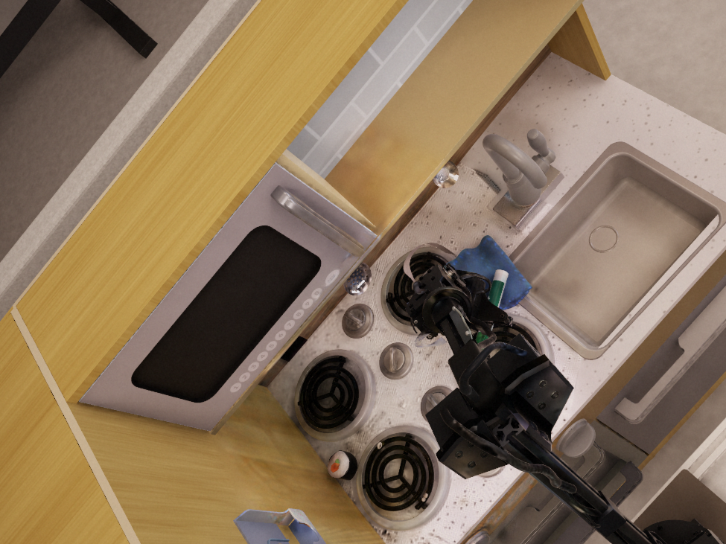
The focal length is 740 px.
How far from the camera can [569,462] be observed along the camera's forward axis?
1.036m

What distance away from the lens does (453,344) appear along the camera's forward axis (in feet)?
2.126

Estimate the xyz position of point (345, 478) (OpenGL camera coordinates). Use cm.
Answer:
(-2.4, -28.5, -102.3)

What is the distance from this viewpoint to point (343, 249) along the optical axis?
0.829 metres

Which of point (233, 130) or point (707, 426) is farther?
point (707, 426)

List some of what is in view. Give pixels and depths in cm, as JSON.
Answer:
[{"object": "hanging strainer ladle", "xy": [364, 286], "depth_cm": 107.3}, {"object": "cabinet door", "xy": [654, 394], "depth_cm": 99.7}, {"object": "panel knob", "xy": [578, 446], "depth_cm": 94.9}, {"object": "tap spout", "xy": [505, 161], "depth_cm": 93.7}, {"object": "microwave door", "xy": [255, 251], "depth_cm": 75.6}]

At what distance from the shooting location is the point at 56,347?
2.435 feet

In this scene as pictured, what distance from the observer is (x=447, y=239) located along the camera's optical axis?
3.563 feet

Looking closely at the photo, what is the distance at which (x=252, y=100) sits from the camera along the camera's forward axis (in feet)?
2.355

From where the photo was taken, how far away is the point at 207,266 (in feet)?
2.355

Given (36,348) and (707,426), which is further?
(707,426)

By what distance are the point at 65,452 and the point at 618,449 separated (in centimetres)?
83.2

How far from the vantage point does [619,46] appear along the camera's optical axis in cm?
173.5

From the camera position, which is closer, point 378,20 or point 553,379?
point 553,379

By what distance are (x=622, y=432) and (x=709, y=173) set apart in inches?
16.34

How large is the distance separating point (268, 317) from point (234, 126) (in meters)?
0.223

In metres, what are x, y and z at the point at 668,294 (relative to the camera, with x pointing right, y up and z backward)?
(0.374, -0.027, -0.903)

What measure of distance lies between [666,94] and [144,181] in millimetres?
1293
